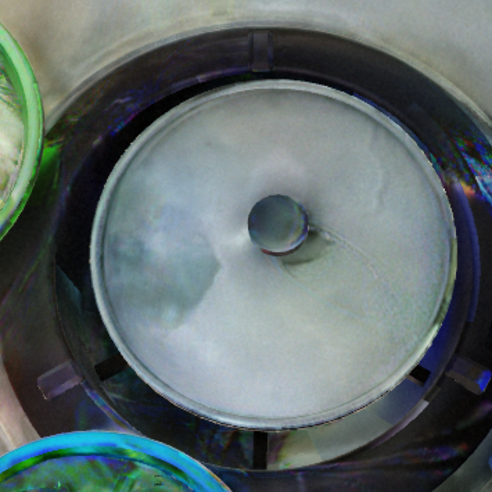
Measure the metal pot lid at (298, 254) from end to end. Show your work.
Physical size ≈ 25.0 cm
Opposite edges: (89, 254), (457, 254)
Apparent size = 457 - 89 = 368 px
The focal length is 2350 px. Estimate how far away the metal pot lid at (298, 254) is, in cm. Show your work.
Distance = focal length × physical size / apparent size = 2350 × 25.0 / 368 = 159.6 cm
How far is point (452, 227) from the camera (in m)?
1.606
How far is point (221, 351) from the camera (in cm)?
156.2
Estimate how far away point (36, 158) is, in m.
1.603
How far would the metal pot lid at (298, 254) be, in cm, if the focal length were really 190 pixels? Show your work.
Distance = focal length × physical size / apparent size = 190 × 25.0 / 368 = 12.9 cm
